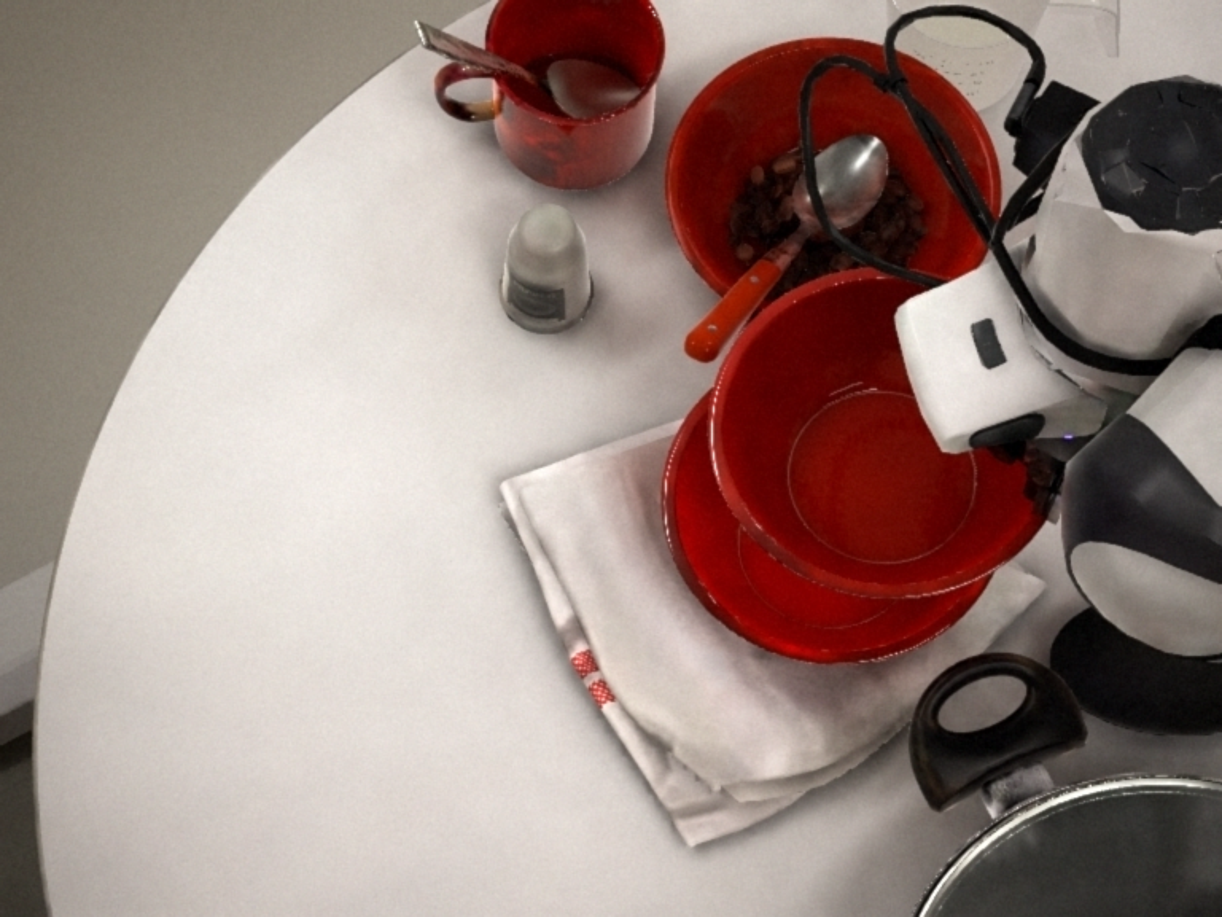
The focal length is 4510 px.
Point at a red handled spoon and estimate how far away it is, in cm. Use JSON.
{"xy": [716, 336], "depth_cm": 210.0}
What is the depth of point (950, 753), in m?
1.999
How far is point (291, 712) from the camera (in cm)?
211.6
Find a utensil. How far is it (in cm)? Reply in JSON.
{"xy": [586, 86], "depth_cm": 223.1}
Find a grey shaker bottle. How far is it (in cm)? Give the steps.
Location: (537, 249)
Edge pixels: (504, 269), (588, 269)
Span in pixels = 588 - 504 = 84 px
Actual span ≈ 4.0 cm
Depth = focal length × actual span / span in pixels = 4510 × 4.0 / 84 = 214.8 cm
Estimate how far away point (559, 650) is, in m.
2.131
